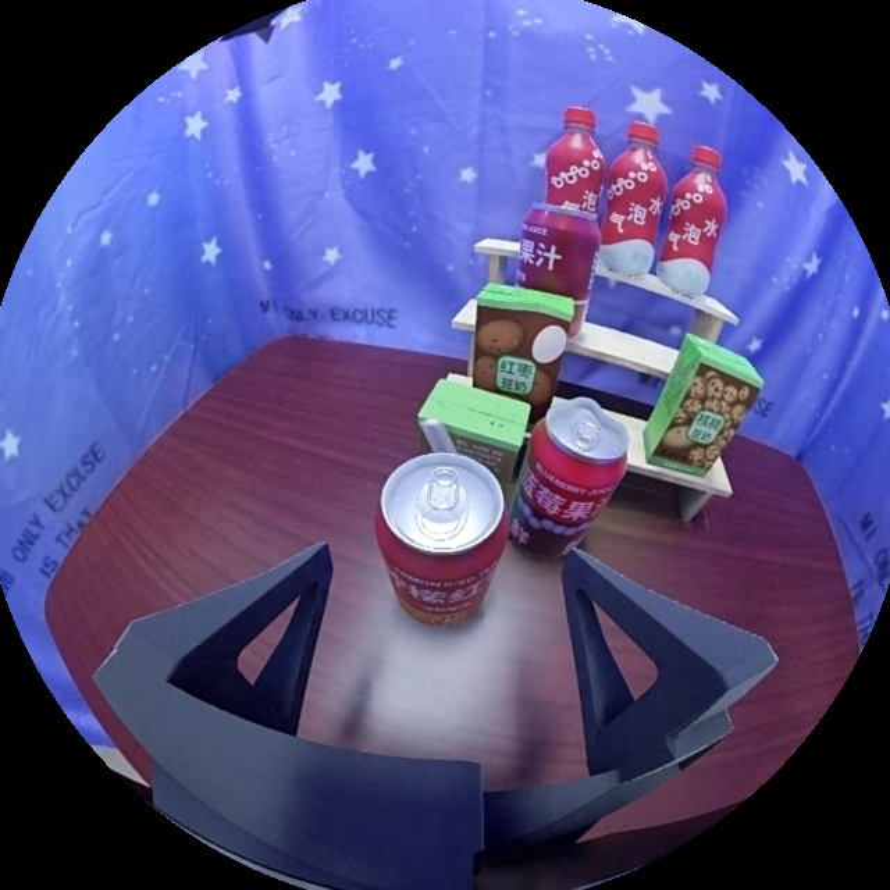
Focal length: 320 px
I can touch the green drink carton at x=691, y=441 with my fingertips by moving 19.3 centimeters right, 0.4 centimeters up and 11.0 centimeters forward.
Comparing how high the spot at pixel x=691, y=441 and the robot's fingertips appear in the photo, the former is higher.
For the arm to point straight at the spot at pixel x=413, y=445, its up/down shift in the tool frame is 4.7 centimeters down.
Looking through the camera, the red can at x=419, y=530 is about 13.2 centimeters away.
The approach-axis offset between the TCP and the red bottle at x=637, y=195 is 17.7 centimeters.
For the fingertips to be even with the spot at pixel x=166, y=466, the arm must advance 16.5 centimeters.
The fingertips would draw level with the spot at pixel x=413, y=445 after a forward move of 21.5 centimeters.
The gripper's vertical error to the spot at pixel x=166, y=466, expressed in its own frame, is 5.7 centimeters down.
